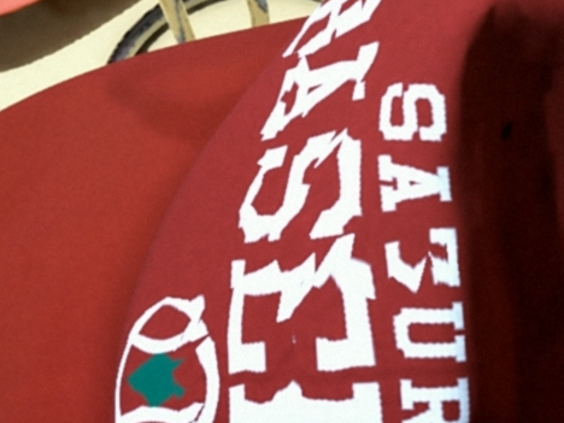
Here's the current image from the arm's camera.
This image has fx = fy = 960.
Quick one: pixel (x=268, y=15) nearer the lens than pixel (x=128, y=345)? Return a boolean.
False
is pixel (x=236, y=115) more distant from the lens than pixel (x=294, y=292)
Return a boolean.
True
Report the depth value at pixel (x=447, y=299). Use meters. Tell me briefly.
It's 0.109 meters away.
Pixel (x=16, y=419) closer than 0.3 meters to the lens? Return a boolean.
True
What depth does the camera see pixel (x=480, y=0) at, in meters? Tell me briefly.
About 0.110 meters from the camera.
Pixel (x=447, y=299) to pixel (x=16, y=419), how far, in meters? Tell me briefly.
It comes to 0.091 meters.
